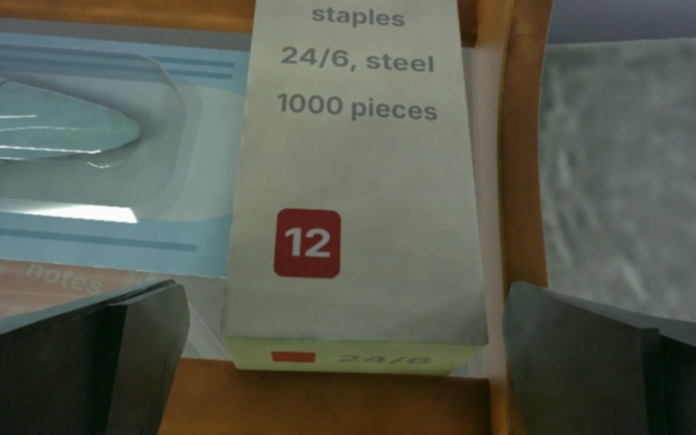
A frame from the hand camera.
The along-axis distance from the fingertips to the spot at pixel 552,244 works out to 15.8 cm.
The along-axis distance from the fingertips to the spot at pixel 184,60 works out to 9.2 cm.
The along-axis distance from the fingertips to the spot at pixel 468,239 works out to 1.3 cm.
Relative to the end effector, the spot at pixel 184,60 falls on the left.
